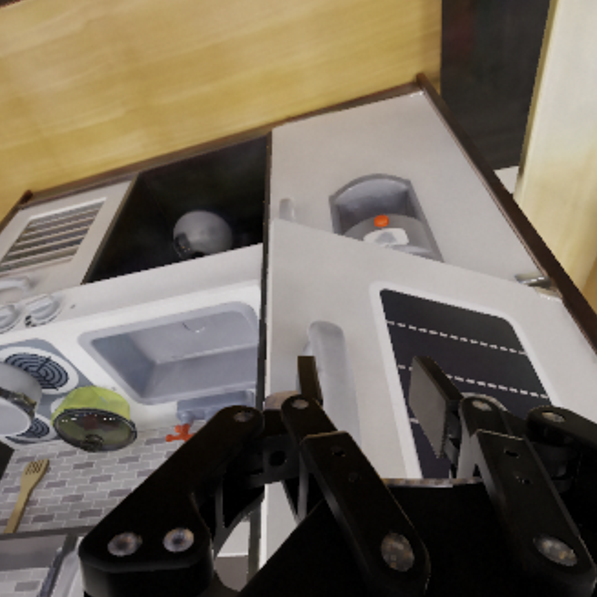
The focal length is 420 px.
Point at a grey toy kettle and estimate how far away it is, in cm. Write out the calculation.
Position in the image: (209, 221)
Endpoints: (173, 239), (230, 226)
Span in pixels = √((230 − 173)² + (239 − 226)²) = 58 px
True span ≈ 12.6 cm
Distance = focal length × true span ÷ span in pixels = 420 × 12.6 ÷ 58 = 91.2 cm
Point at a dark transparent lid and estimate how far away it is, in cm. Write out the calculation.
Position in the image: (110, 437)
Endpoints: (55, 429), (136, 429)
Span in pixels = 136 − 55 = 81 px
True span ≈ 11.6 cm
Distance = focal length × true span ÷ span in pixels = 420 × 11.6 ÷ 81 = 60.1 cm
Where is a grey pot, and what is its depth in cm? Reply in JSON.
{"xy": [6, 395], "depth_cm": 58.5}
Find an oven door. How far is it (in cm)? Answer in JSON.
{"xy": [30, 258], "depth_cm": 78.3}
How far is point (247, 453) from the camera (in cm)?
11.8
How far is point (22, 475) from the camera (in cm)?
76.1
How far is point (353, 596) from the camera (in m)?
0.069
